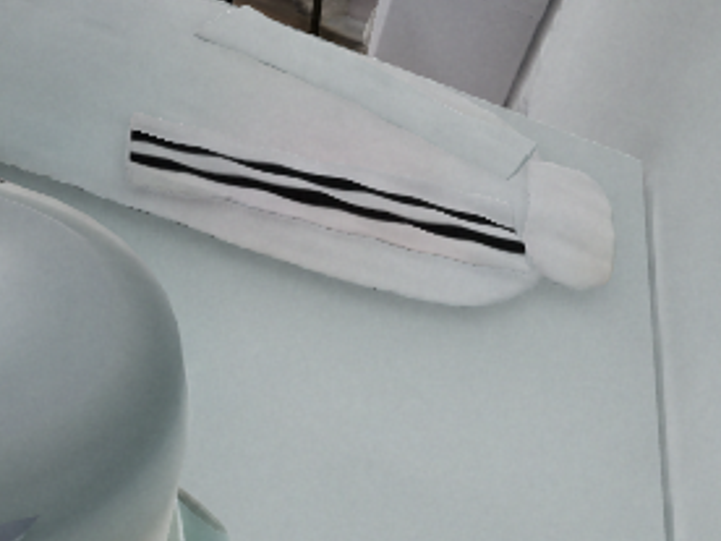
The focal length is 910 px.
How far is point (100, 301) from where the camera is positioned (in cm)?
12.1

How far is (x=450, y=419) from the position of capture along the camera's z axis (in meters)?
0.43

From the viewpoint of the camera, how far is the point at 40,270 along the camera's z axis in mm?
123

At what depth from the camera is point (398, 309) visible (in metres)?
0.48

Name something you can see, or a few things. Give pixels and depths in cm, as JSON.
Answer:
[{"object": "white cloth", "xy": [411, 165], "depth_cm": 55.9}]

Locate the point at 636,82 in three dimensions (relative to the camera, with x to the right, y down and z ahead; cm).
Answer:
(26.0, -17.3, 87.5)

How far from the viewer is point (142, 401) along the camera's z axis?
0.11 metres

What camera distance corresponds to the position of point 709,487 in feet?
1.34

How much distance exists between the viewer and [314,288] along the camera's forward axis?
18.81 inches

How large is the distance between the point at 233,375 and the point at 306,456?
0.05 metres

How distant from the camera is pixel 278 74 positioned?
1.956 ft

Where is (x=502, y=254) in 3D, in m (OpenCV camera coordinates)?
(0.081, -0.007, 0.516)
